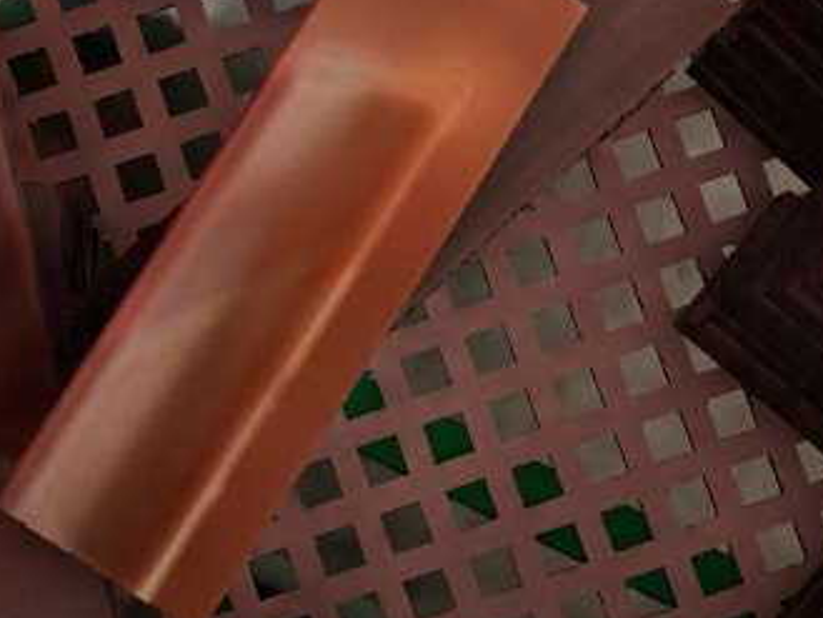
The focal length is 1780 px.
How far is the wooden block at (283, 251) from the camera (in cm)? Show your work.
True size ≈ 4.7 cm
Opposite edges: (190, 193), (394, 321)
Size in the image = √((394 - 190)² + (321 - 193)²) = 241 px
Depth = focal length × true size / size in the image = 1780 × 4.7 / 241 = 34.7 cm
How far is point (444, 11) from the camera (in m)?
0.355
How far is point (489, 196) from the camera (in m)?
0.363
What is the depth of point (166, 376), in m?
0.346
